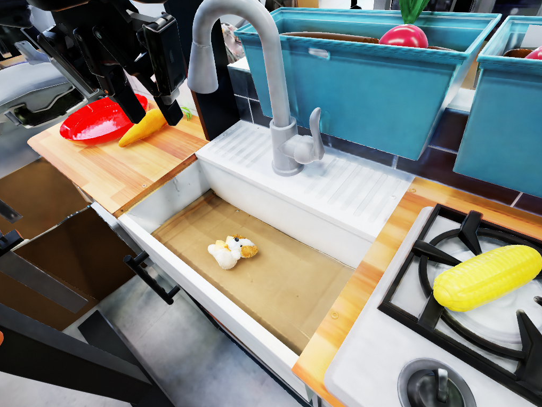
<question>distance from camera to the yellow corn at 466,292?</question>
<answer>19.5 centimetres</answer>
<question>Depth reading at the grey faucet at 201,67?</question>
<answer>31.4 centimetres</answer>
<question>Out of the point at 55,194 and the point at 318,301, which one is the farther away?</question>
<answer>The point at 55,194</answer>
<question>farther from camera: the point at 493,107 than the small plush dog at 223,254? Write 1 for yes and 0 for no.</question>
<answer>0</answer>
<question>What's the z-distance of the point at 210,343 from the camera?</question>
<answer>80.1 centimetres</answer>
